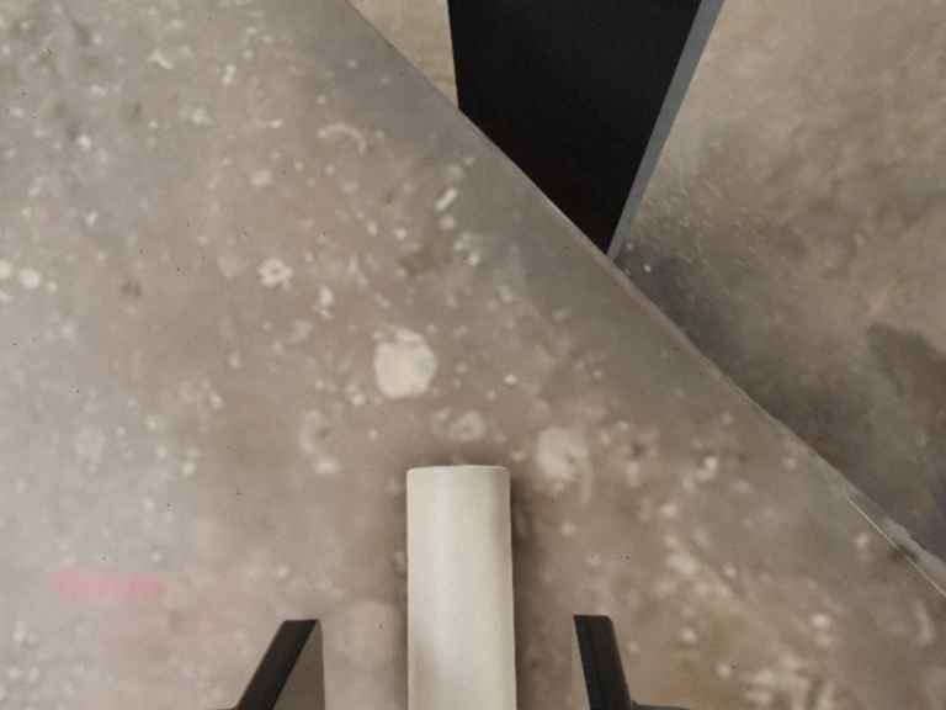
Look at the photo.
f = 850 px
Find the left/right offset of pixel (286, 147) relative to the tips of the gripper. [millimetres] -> left: 45 millimetres
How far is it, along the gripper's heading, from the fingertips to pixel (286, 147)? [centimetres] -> 6.7 centimetres
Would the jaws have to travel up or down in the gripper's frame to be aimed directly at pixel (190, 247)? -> up
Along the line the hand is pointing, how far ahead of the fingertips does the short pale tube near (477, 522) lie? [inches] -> 0.6 inches
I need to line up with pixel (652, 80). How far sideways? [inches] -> right: 3.4 inches
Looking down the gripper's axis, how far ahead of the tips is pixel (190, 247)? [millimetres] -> 58 millimetres
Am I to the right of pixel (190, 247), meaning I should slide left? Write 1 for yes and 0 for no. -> 1
